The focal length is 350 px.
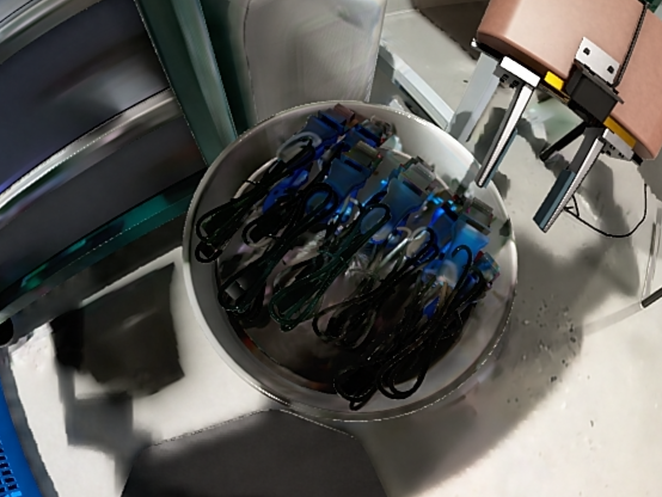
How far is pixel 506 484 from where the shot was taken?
497mm

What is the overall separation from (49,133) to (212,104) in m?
0.172

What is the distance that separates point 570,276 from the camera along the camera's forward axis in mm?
649

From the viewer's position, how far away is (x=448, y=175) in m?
0.357

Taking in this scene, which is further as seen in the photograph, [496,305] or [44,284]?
[44,284]

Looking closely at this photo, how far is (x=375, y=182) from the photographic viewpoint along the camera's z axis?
35.1cm

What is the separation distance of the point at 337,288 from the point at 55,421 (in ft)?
2.106

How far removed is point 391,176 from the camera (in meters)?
0.309

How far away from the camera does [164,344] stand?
1.813 feet

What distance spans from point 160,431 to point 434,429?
18.78 inches

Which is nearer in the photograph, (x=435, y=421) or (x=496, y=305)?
(x=496, y=305)

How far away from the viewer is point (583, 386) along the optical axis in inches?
22.32

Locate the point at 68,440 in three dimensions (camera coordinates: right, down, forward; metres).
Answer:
(-0.497, 0.373, 0.464)

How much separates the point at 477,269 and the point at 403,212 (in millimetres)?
75

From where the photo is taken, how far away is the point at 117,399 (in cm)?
50.8

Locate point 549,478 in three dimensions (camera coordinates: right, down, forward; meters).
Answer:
(0.453, 0.445, 0.499)

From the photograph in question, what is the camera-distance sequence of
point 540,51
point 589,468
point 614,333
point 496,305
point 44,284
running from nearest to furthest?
point 540,51 < point 496,305 < point 44,284 < point 589,468 < point 614,333

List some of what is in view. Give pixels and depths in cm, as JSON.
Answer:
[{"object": "adapter", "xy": [394, 208], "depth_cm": 27.9}]
